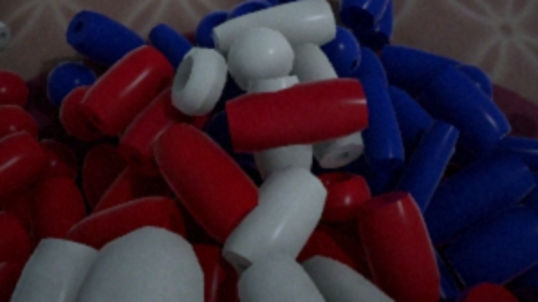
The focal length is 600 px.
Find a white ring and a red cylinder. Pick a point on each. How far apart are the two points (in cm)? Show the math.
White ring: pixel (197, 96), depth ≈ 14.2 cm
Red cylinder: pixel (385, 234), depth ≈ 12.9 cm
Offset across the image ≈ 5.1 cm
Depth offset = 14.2 - 12.9 = 1.3 cm
Distance = √(offset across the image² + depth offset²) = √(5.1² + 1.3²) = 5.3 cm
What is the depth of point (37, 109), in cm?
19.6
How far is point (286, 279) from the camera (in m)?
0.111
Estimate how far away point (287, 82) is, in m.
0.140
